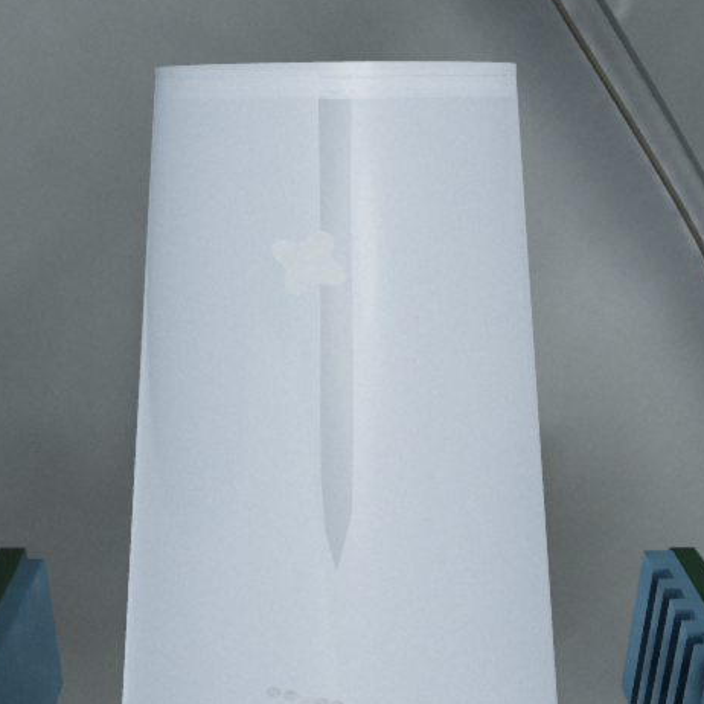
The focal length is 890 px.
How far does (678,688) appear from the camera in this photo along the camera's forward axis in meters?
0.113

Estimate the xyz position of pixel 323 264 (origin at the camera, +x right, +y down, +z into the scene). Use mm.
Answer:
(-3, -10, 103)

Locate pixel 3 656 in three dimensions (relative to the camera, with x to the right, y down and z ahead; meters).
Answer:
(-0.041, 0.036, 0.105)

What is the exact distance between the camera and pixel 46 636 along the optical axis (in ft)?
0.399

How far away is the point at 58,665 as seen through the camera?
0.128 m

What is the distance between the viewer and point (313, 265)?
103mm

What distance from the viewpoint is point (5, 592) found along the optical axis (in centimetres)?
11.4

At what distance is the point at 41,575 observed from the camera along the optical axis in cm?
12.0

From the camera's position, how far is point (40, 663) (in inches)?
4.69

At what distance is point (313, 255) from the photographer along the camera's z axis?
0.337 ft

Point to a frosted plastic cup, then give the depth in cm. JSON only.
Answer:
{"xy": [343, 508], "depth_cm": 10.8}
